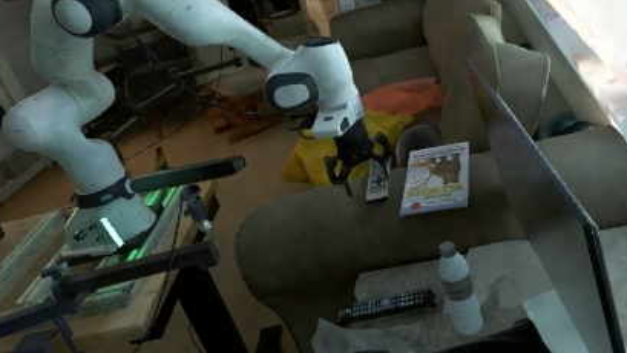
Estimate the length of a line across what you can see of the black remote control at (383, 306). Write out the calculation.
True size ≈ 21.1 cm
Edges: (338, 316), (436, 296)
Size in the image = sqrt((436 - 338)^2 + (316 - 296)^2) = 100 px
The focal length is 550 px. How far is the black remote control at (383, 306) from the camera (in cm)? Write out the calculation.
Distance = focal length * true size / size in the image = 550 * 21.1 / 100 = 116.0 cm
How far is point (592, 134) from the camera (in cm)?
127.6
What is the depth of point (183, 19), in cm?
100.2
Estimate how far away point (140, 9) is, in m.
1.01
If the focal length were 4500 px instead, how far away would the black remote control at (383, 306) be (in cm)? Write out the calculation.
Distance = focal length * true size / size in the image = 4500 * 21.1 / 100 = 949.5 cm
